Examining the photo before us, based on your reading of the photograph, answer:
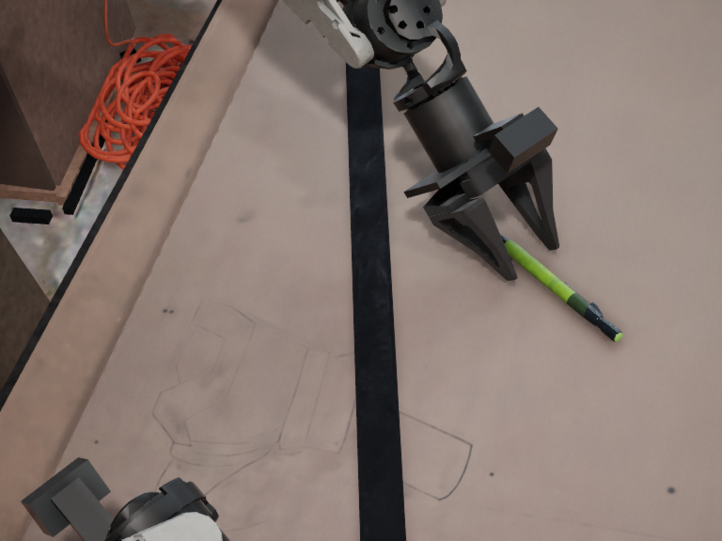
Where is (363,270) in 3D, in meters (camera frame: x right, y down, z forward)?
(0.002, 0.000, 1.105)

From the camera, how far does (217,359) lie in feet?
3.480

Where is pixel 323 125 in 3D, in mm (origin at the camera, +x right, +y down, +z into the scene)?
(-34, -131, 1229)

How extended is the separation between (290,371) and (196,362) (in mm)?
77

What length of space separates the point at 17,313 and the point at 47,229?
1.079 ft

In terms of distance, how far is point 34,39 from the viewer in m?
2.300

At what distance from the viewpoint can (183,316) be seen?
1.094m

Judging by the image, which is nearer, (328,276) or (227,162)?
(328,276)

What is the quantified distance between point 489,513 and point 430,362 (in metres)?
0.141

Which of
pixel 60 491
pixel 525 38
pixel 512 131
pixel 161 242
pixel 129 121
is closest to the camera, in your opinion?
pixel 60 491

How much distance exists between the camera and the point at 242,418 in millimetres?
1020

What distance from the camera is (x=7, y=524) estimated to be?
3.239ft

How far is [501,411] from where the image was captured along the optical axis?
3.282 feet

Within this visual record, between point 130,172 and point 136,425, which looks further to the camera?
point 130,172

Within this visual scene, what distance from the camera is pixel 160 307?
1102 millimetres

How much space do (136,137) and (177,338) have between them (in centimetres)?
142.8

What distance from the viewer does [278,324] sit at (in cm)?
107.8
